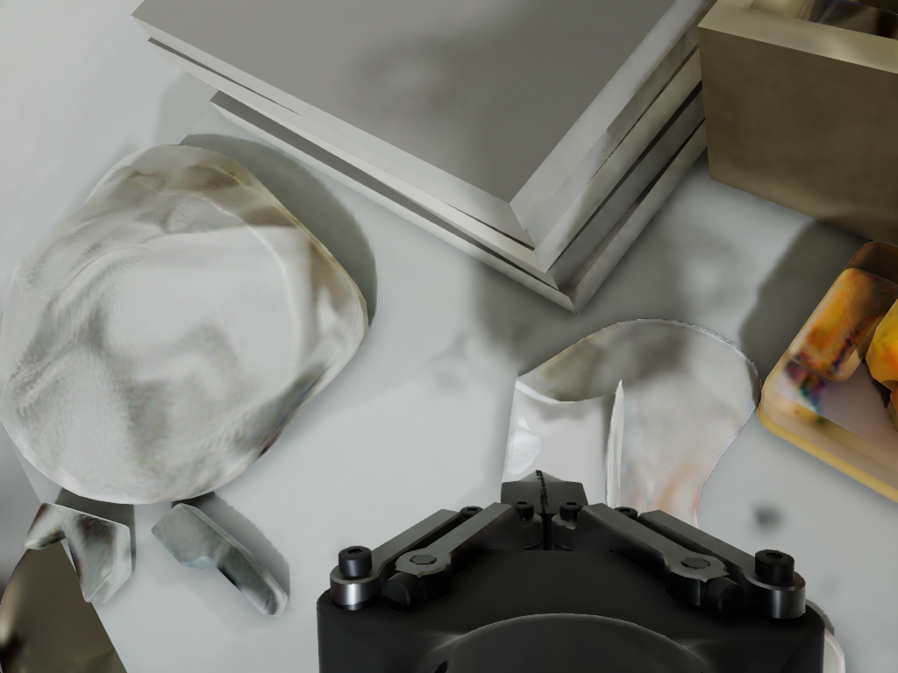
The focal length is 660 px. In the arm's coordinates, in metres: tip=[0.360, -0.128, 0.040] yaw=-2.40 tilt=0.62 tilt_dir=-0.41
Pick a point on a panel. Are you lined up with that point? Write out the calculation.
Panel: pixel (610, 176)
Spot straight below the gripper: (557, 493)
Offset right in the image: about 0.039 m
Offset up in the image: about 0.122 m
Image right, in the arm's axes = (cos(yaw), sin(yaw)) = (cos(-2.40), sin(-2.40)) = (-0.737, -0.675)
Image up, in the arm's axes = (-sin(yaw), cos(yaw)) = (0.675, -0.737)
Move = offset right * image right + offset up * image up = 0.039 * (-0.737, -0.675) + 0.122 * (0.675, -0.737) = (0.054, -0.116) m
Goal = tip + move = (0.360, -0.128) + (0.054, -0.116) = (0.414, -0.244) m
Length of the move = sqrt(0.054^2 + (-0.116)^2) = 0.128 m
Lined up (within 0.02 m)? 0.128 >= 0.02, so no
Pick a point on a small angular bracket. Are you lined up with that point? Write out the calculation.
Small angular bracket: pixel (101, 579)
Spot straight below the gripper: (557, 493)
Offset right in the image: about -0.232 m
Offset up in the image: about -0.029 m
Image right, in the arm's axes = (cos(yaw), sin(yaw)) = (cos(-2.40), sin(-2.40)) = (-0.737, -0.675)
Image up, in the arm's axes = (-sin(yaw), cos(yaw)) = (0.675, -0.737)
Move = offset right * image right + offset up * image up = -0.232 * (-0.737, -0.675) + (-0.029) * (0.675, -0.737) = (0.151, 0.178) m
Goal = tip + move = (0.360, -0.128) + (0.151, 0.178) = (0.511, 0.050) m
Length of the move = sqrt(0.151^2 + 0.178^2) = 0.233 m
Lined up (within 0.02 m)? 0.233 >= 0.02, so no
